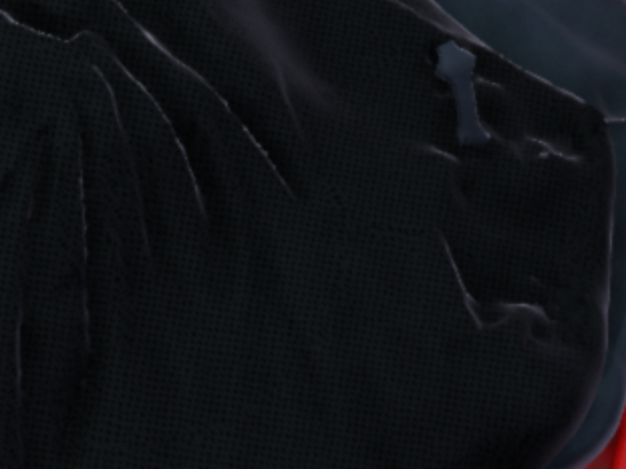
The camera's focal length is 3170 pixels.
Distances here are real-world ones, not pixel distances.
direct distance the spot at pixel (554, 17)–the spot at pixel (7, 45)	204 millimetres
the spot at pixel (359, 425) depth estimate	925 millimetres
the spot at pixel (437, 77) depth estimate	991 millimetres
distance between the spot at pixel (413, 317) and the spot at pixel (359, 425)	37 millimetres
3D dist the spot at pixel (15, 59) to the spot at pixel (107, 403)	103 millimetres
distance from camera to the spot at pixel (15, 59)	912 millimetres
